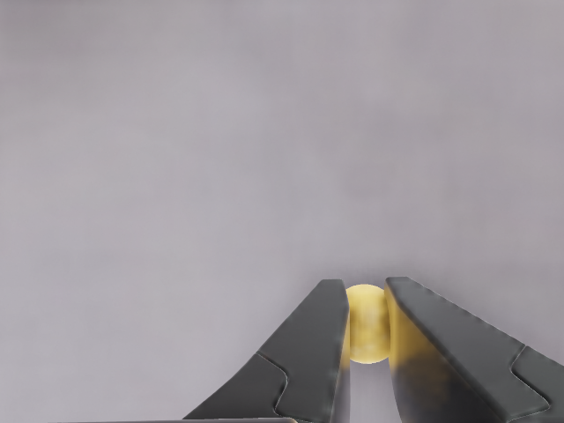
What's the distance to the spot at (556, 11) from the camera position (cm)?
13.1 cm
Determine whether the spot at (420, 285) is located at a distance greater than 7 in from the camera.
no
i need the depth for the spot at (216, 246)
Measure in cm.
13.8 cm
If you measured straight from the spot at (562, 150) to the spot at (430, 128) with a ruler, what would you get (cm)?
2.9 cm
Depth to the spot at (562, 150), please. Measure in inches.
5.3 in
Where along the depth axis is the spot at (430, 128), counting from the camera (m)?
0.134 m
